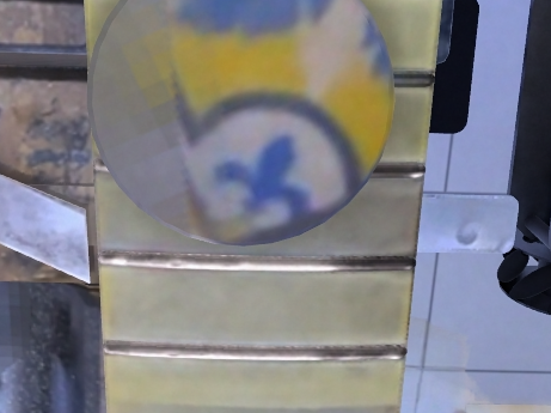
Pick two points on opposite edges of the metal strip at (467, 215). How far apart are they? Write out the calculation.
Actual size ≈ 1.5 cm
Opposite edges: (467, 252), (468, 194)
Size in pixels = √((468 − 467)² + (252 − 194)²) = 58 px
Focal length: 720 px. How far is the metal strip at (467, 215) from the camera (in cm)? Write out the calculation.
Depth = focal length × actual size ÷ size in pixels = 720 × 1.5 ÷ 58 = 18.6 cm
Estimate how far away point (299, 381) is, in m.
0.13
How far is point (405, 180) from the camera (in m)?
0.12
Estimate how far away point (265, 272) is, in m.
0.12
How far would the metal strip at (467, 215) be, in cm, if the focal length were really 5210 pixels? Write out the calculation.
Depth = focal length × actual size ÷ size in pixels = 5210 × 1.5 ÷ 58 = 134.7 cm
